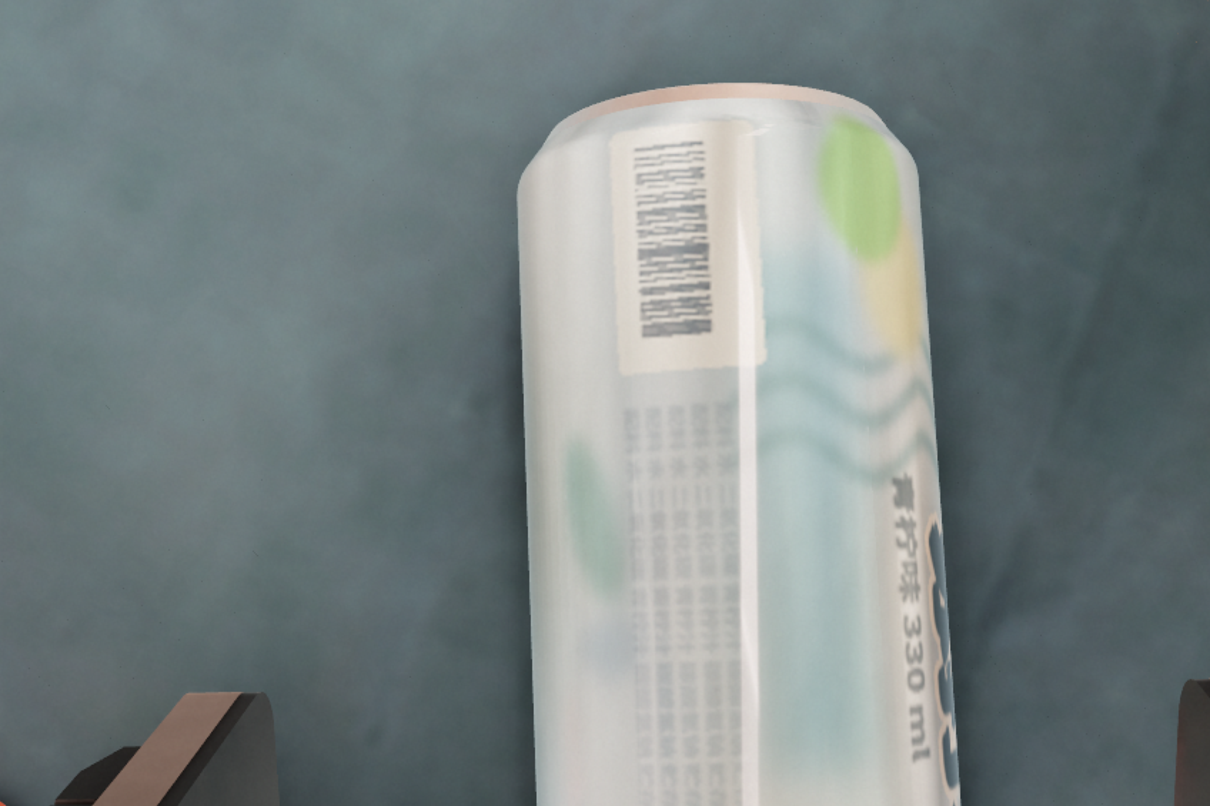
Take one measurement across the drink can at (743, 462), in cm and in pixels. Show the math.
Real size ≈ 5.4 cm
Edge pixels: (526, 469), (937, 456)
Size in the image = sqrt((937 - 526)^2 + (469 - 456)^2) = 411 px
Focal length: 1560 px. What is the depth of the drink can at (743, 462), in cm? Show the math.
Distance from the camera = focal length * real size / size in the image = 1560 * 5.4 / 411 = 20.5 cm
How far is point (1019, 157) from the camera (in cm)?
25.5
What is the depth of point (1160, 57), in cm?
25.9
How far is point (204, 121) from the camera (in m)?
0.248
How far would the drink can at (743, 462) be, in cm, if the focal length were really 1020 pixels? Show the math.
Distance from the camera = focal length * real size / size in the image = 1020 * 5.4 / 411 = 13.4 cm
